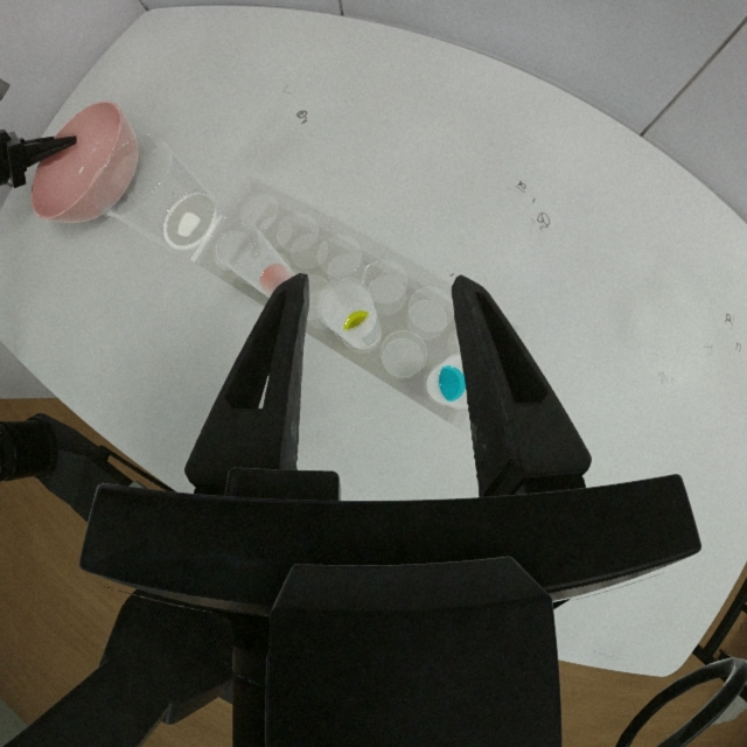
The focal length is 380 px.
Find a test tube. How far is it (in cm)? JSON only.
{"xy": [339, 299], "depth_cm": 23.4}
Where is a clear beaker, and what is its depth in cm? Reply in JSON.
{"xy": [169, 199], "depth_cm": 25.5}
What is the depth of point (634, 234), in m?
0.312
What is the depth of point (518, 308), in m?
0.317
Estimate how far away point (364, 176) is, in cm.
33.1
